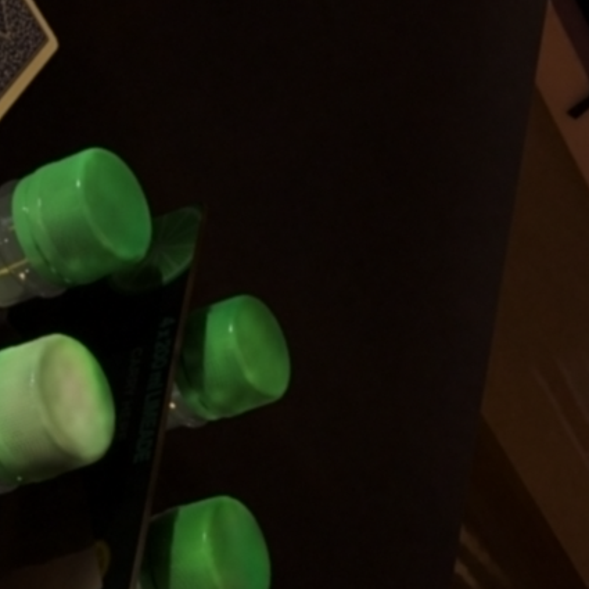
Quick one: depth of point (416,527)? 82.8cm.
Say which is nearer to the lens: point (165,46) or point (433,118). Point (165,46).
How far away from the viewer does point (140,171) sit? 70.0cm.
Depth reading at point (69,25)? 68.6cm.
